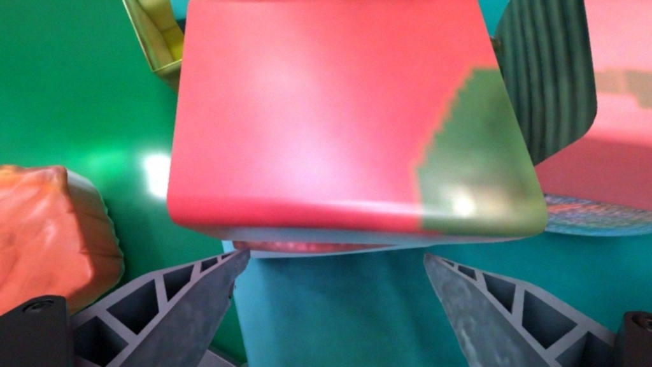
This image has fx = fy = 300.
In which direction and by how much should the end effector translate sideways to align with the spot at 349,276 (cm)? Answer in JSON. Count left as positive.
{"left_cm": -1.0}
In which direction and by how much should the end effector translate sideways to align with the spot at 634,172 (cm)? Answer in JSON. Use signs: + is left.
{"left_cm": -12.6}
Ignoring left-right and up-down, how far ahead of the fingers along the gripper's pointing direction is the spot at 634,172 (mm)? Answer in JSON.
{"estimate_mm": 20}
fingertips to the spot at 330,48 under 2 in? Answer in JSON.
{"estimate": false}
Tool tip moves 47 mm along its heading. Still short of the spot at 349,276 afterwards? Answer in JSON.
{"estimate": true}
